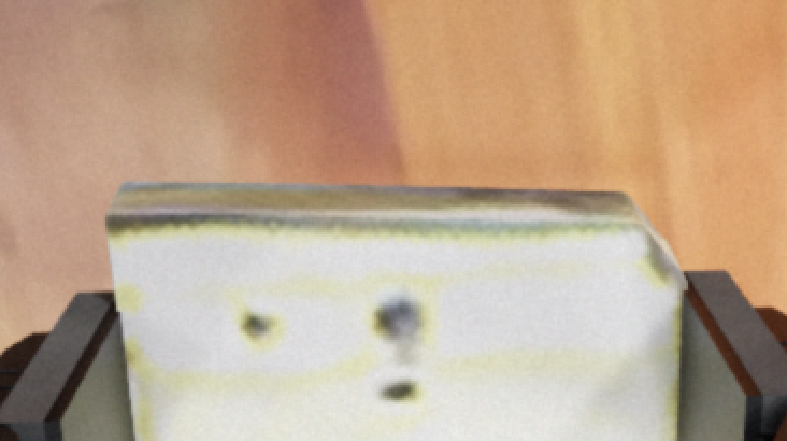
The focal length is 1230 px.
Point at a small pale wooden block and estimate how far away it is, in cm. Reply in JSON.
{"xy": [540, 386], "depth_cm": 14.5}
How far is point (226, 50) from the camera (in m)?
0.208
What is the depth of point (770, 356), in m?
0.124
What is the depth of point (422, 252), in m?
0.140
